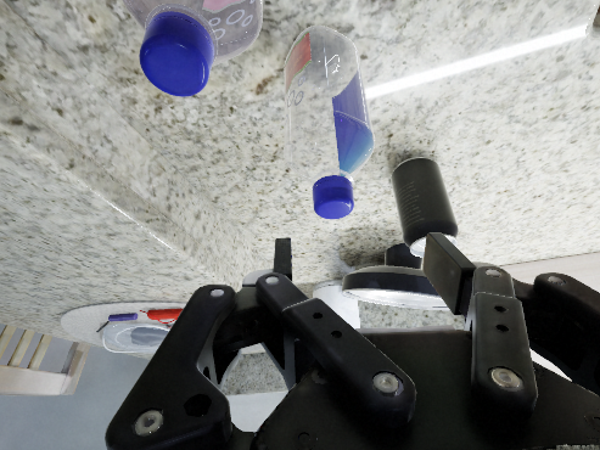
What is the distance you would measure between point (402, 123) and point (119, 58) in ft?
1.01

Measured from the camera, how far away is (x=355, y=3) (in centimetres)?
29.3

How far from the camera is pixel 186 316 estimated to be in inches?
3.97

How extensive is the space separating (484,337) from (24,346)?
1.12 meters

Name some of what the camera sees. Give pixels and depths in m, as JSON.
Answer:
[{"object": "water bottle", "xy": [312, 67], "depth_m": 0.272}, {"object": "soda can", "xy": [420, 206], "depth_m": 0.409}]

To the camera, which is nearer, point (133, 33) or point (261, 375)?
point (133, 33)

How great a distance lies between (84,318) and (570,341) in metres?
0.72

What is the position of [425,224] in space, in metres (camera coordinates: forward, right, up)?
(0.395, 0.146, 0.001)

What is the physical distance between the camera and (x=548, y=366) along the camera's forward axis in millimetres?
696

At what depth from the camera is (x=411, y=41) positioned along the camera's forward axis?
32.3cm

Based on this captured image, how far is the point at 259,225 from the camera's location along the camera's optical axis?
59.5 centimetres

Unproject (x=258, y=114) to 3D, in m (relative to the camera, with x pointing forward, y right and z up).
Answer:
(0.392, -0.047, 0.126)

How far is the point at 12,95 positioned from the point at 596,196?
75.8cm

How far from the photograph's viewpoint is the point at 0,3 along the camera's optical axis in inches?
11.12

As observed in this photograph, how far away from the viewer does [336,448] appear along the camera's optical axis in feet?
0.22

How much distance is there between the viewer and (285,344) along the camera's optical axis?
10.3 centimetres

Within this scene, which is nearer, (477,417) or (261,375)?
(477,417)

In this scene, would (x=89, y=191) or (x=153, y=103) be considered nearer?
(x=89, y=191)
